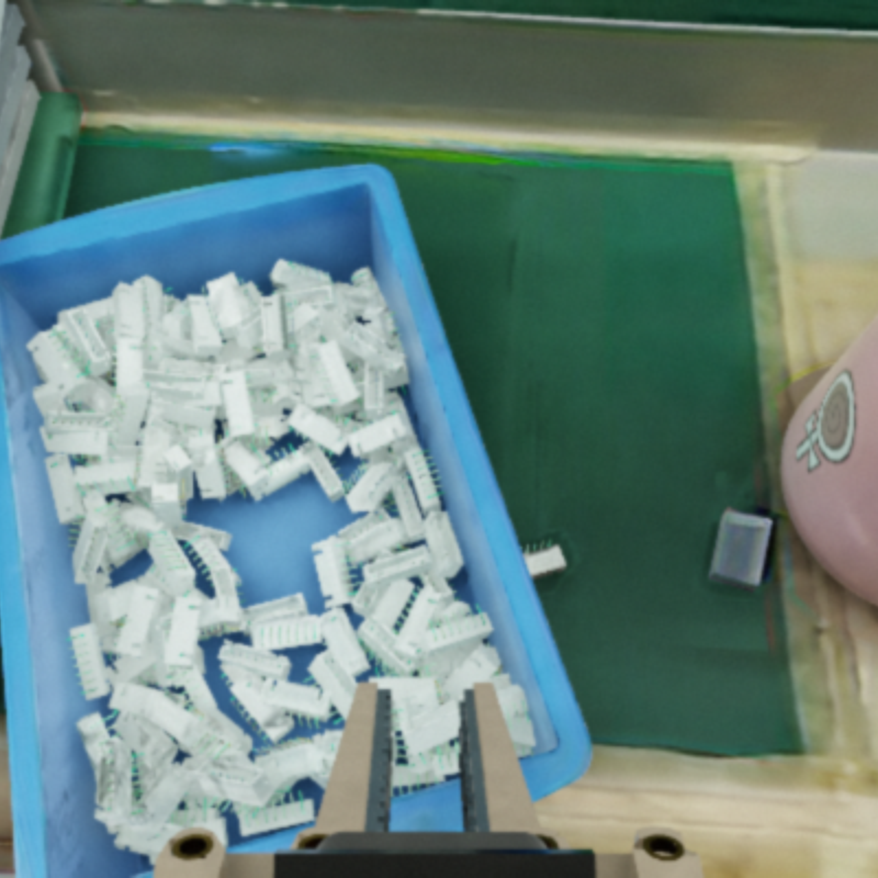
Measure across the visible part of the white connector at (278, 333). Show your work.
Physical size ≈ 2.1 cm
Endpoints: (276, 296), (281, 359)
Size in the image = √((281 - 276)² + (359 - 296)²) = 63 px
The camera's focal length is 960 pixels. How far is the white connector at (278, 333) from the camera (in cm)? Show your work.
Distance from the camera = focal length × physical size / size in the image = 960 × 2.1 / 63 = 32.0 cm
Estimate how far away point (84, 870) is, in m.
0.232
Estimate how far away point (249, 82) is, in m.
0.366
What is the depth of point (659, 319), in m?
0.345
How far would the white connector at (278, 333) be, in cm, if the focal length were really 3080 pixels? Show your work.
Distance from the camera = focal length × physical size / size in the image = 3080 × 2.1 / 63 = 102.7 cm
